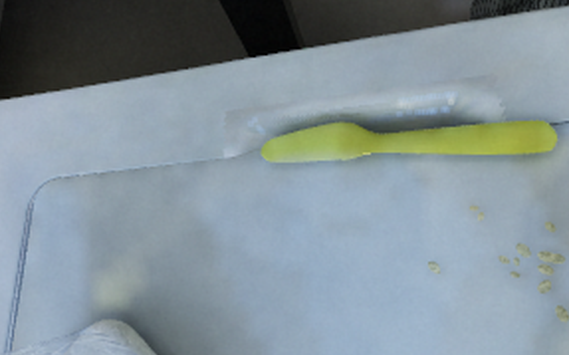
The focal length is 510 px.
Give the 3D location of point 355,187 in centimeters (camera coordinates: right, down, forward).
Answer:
(4.3, 0.6, 32.5)

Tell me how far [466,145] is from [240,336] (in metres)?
0.175

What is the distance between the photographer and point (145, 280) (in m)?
0.333

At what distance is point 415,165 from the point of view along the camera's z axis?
322 millimetres

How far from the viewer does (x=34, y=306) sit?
0.349m

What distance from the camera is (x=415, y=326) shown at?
0.946 ft

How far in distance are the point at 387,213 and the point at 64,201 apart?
23.5 centimetres

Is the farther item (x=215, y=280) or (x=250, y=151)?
(x=250, y=151)

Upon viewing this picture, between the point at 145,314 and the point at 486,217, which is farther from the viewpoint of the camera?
the point at 145,314

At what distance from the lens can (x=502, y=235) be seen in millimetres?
297

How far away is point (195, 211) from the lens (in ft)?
1.124

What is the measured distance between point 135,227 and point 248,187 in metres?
0.085

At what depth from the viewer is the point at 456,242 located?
0.300 m

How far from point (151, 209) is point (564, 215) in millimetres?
249

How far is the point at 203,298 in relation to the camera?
0.319 meters

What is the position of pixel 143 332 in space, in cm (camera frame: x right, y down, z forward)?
(-9.1, 9.9, 32.1)

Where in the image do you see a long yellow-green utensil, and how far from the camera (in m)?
[480, 137], 0.315 m

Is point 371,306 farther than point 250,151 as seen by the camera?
No
